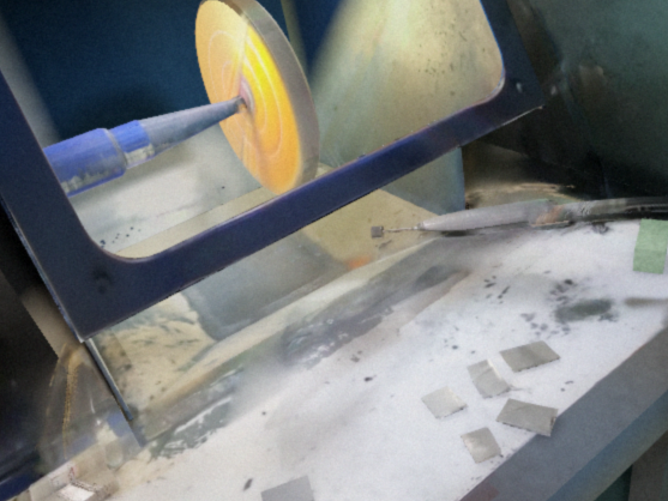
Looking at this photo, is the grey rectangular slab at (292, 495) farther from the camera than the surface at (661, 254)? no
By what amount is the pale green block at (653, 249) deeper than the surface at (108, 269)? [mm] roughly 165 mm
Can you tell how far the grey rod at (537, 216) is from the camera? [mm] roughly 590 mm
